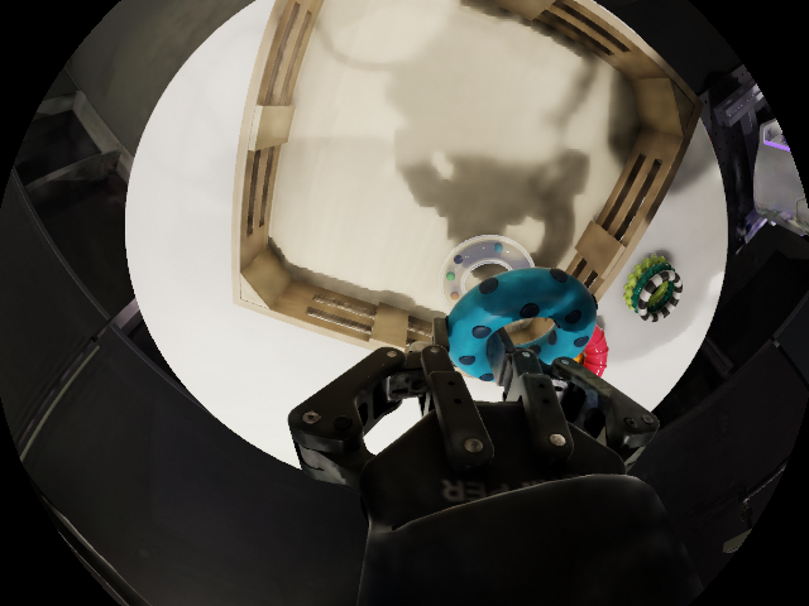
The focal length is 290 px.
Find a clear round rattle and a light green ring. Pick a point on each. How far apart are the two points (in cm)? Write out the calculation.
Clear round rattle: at (486, 244), depth ≈ 20.6 cm
Light green ring: at (649, 263), depth ≈ 20.4 cm
Difference across the image ≈ 17.6 cm
Depth difference = 20.6 - 20.4 = 0.2 cm
Straight-line distance = √(difference across the image² + depth difference²) = √(17.6² + 0.2²) = 17.6 cm
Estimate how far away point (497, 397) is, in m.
0.35
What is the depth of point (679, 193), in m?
0.17
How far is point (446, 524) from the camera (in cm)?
3.6
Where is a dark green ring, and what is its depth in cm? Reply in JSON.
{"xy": [646, 274], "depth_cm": 20.3}
